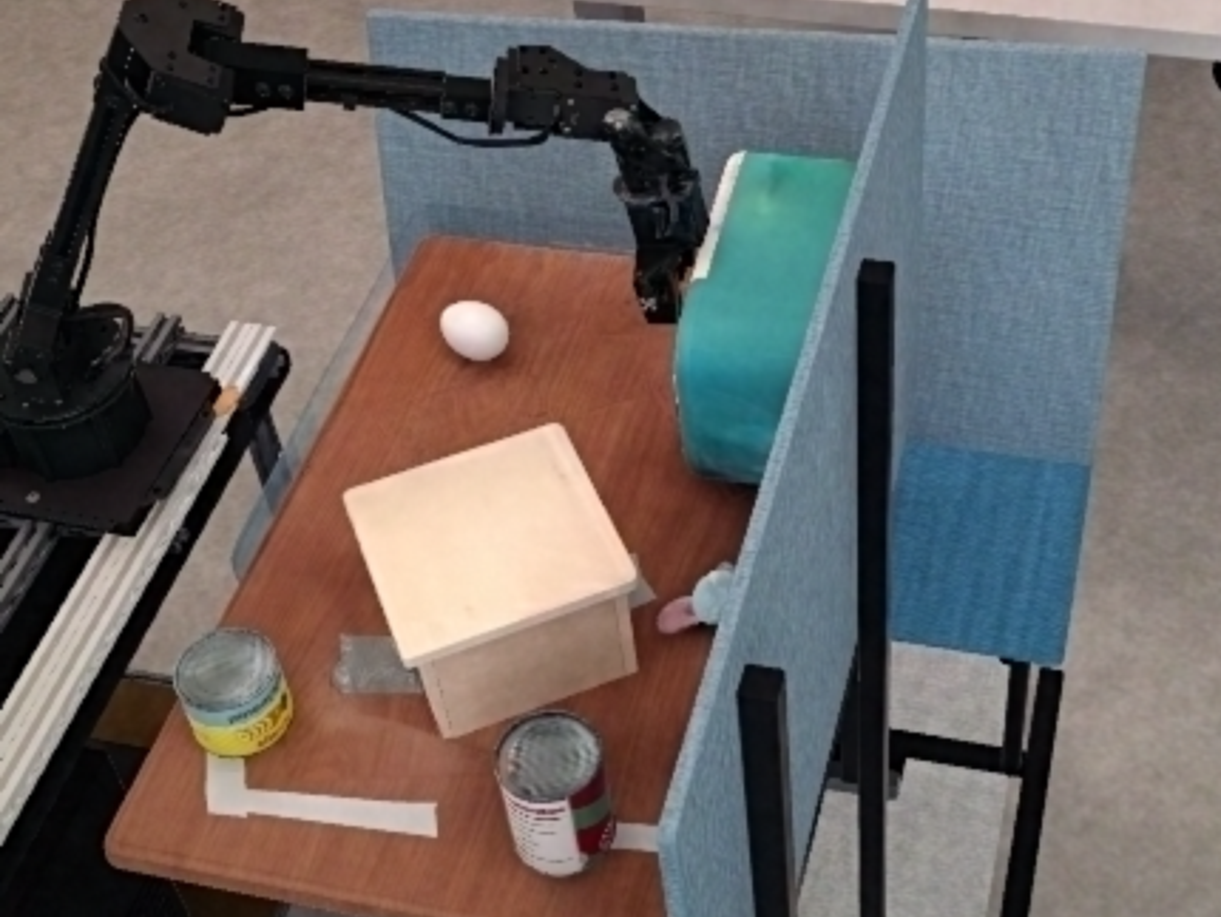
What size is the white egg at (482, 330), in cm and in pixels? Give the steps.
True span ≈ 4.9 cm
Edges: (442, 330), (508, 330)
Span in the image = 508 - 442 = 66 px
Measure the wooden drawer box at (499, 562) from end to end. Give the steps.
True span ≈ 17.1 cm
Edges: (460, 454), (550, 703)
Span in the image = sqrt((550 - 460)^2 + (703 - 454)^2) = 265 px
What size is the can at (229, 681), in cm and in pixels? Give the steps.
True span ≈ 8.2 cm
Edges: (208, 633), (260, 751)
Span in the image = sqrt((260 - 208)^2 + (751 - 633)^2) = 129 px
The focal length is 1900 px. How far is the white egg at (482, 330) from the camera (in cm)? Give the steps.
Distance = focal length * true span / span in the image = 1900 * 4.9 / 66 = 141.1 cm
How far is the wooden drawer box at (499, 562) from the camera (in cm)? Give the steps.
Distance = focal length * true span / span in the image = 1900 * 17.1 / 265 = 122.6 cm
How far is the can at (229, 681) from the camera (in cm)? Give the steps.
Distance = focal length * true span / span in the image = 1900 * 8.2 / 129 = 120.8 cm
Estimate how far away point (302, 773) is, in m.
1.186
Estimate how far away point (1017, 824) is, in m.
1.873
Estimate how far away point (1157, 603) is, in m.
2.073
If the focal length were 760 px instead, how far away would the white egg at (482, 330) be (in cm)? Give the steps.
Distance = focal length * true span / span in the image = 760 * 4.9 / 66 = 56.4 cm
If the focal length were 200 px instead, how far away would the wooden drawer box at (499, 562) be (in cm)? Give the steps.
Distance = focal length * true span / span in the image = 200 * 17.1 / 265 = 12.9 cm
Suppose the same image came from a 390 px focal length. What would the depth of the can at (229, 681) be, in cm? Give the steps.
Distance = focal length * true span / span in the image = 390 * 8.2 / 129 = 24.8 cm
